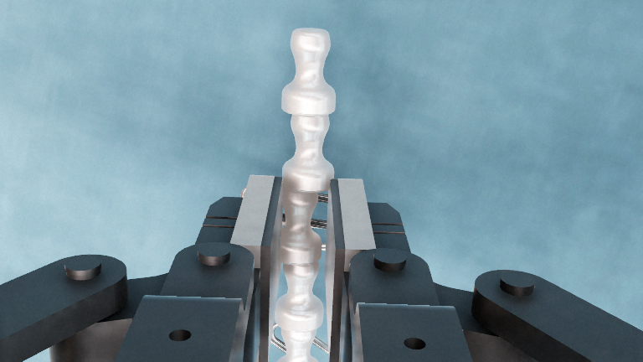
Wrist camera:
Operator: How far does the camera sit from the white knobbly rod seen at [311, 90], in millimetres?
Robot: 147 mm
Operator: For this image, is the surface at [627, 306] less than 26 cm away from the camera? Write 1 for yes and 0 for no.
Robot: 1
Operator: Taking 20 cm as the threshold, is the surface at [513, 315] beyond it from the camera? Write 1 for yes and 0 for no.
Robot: 0
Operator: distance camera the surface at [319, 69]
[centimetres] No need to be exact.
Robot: 15 cm
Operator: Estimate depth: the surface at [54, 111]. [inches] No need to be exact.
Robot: 7 in
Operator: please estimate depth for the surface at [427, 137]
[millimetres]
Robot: 187 mm
